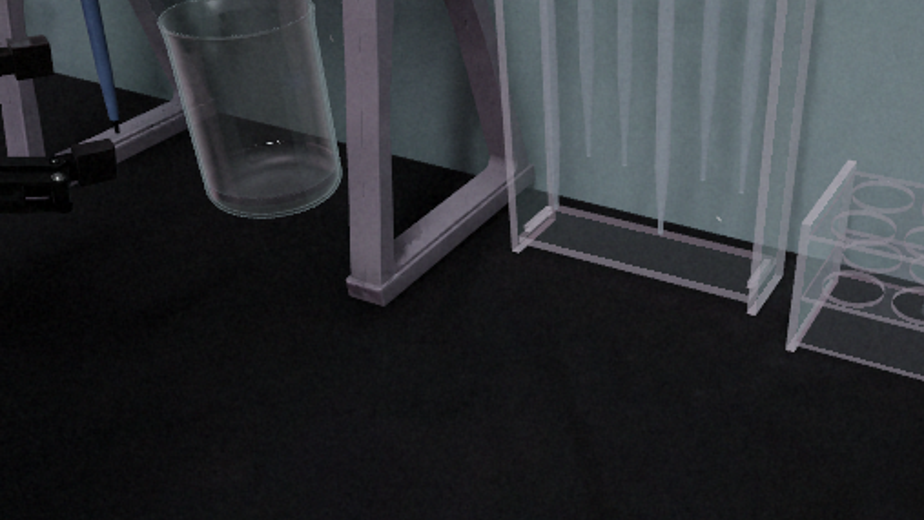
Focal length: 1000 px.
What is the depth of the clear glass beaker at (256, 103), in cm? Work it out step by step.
Real size ≈ 8.6 cm
Endpoints: (186, 120), (325, 87)
Size in pixels = √((325 - 186)² + (120 - 87)²) = 143 px
Depth = focal length · real size / size in pixels = 1000 · 8.6 / 143 = 60.1 cm
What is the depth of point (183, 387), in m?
0.50
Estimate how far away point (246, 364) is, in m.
0.52
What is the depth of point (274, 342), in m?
0.53
